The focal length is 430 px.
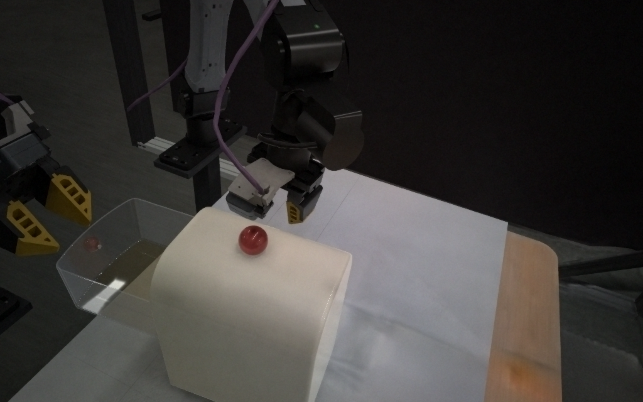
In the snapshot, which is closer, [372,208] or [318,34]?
[318,34]

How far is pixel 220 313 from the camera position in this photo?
1.216 feet

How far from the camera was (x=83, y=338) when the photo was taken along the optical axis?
543 mm

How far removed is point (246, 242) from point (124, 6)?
4.907 ft

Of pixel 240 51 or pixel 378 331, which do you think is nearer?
pixel 240 51

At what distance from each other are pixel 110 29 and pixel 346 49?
1433 mm

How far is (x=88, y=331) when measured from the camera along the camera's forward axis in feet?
1.807

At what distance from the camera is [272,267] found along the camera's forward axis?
15.19 inches

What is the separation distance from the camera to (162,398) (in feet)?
1.627

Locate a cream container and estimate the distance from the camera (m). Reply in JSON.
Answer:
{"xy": [247, 294], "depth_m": 0.368}

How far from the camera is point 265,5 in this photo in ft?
1.506

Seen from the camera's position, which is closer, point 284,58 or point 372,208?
point 284,58

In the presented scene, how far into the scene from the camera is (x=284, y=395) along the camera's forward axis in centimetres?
41.5

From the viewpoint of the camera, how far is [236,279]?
1.226ft

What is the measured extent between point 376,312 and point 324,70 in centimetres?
34.5

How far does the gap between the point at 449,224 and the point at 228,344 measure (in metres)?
0.520

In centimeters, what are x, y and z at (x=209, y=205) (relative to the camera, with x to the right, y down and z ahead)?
(-25.0, 0.9, 95.8)

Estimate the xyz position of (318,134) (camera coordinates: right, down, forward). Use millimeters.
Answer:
(-3, -72, 461)
